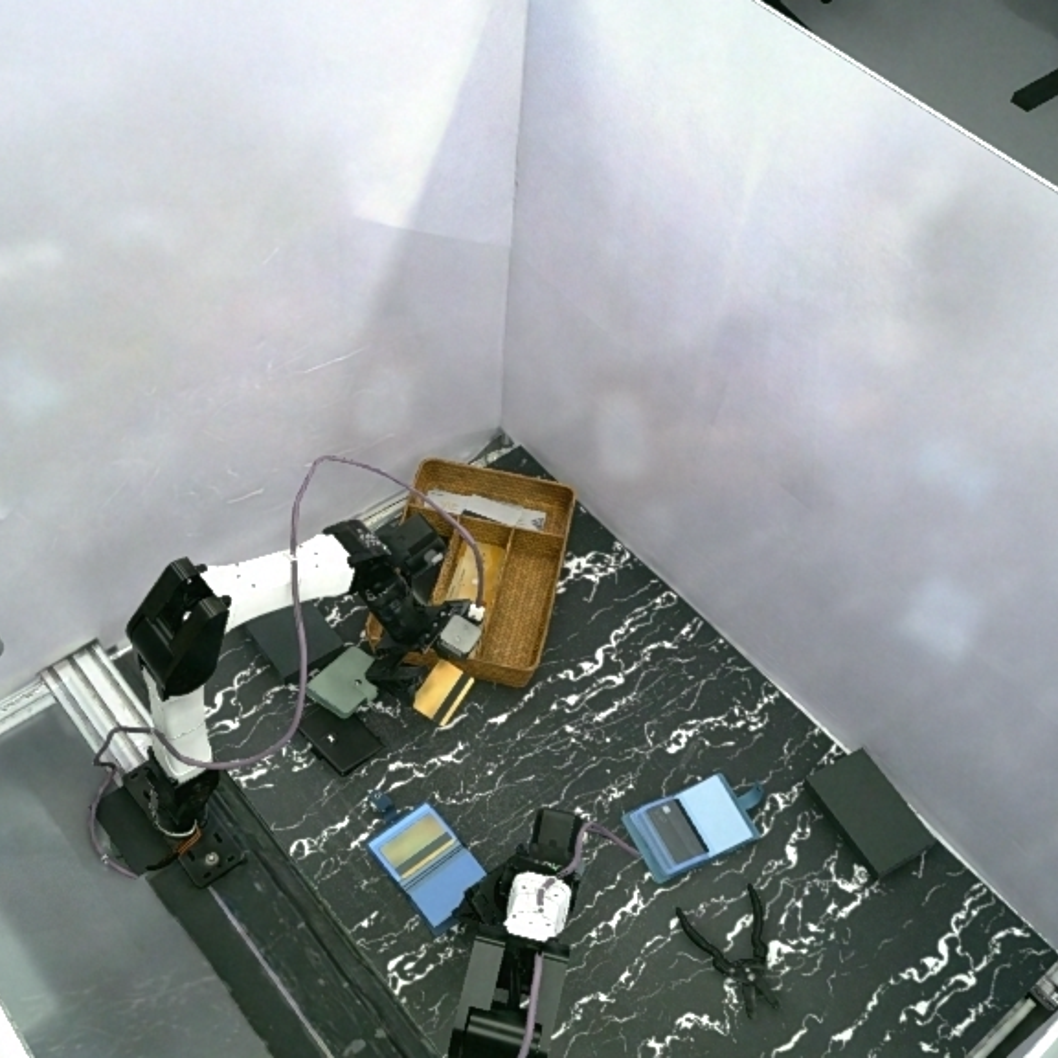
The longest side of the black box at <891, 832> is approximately 0.16 meters.
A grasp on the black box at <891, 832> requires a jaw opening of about 0.10 meters.
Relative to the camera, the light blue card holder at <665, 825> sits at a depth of 1.77 meters.
